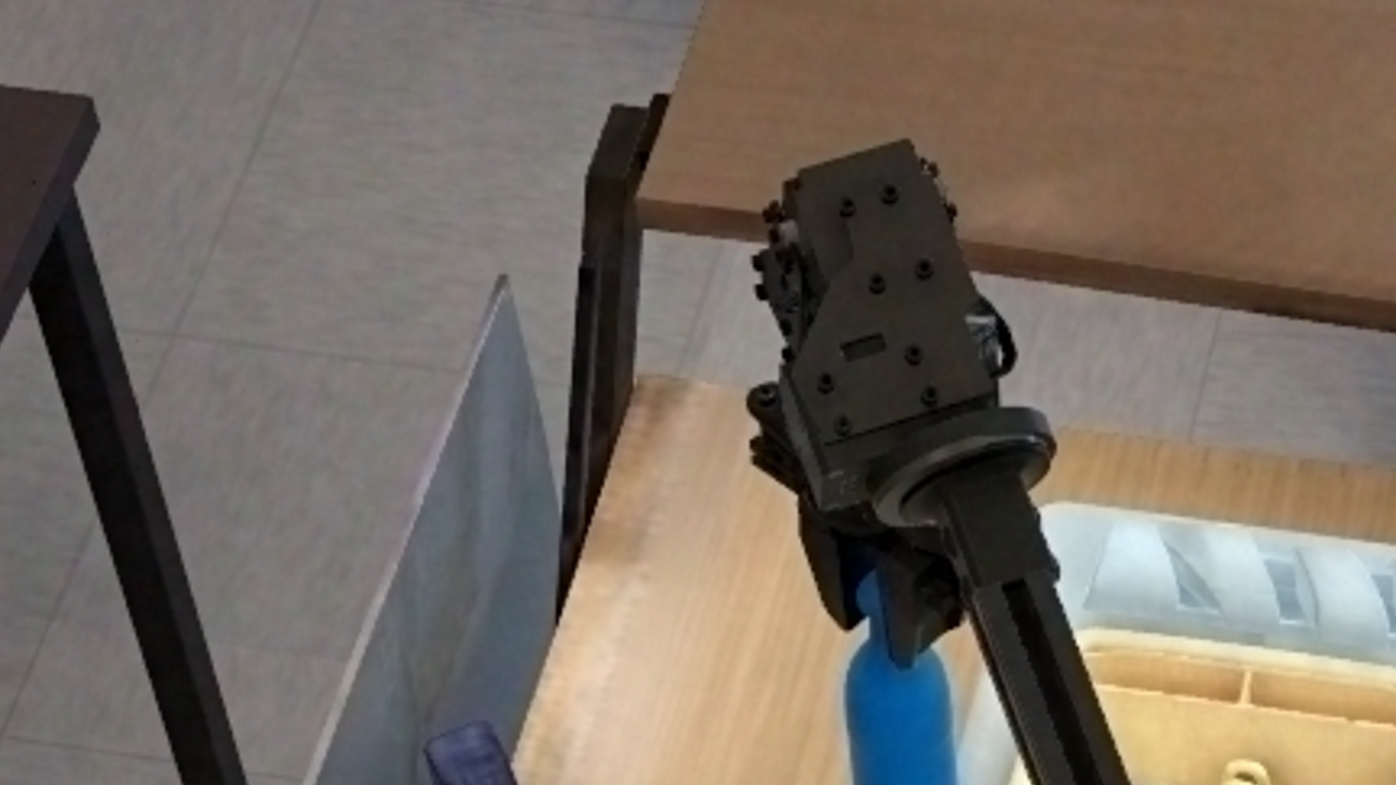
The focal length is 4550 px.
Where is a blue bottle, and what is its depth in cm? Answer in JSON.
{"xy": [899, 751], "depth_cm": 133.1}
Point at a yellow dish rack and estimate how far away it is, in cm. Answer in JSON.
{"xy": [1252, 696], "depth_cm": 144.0}
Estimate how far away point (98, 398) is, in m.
2.029
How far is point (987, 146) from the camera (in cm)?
159.8
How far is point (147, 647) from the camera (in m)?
2.173
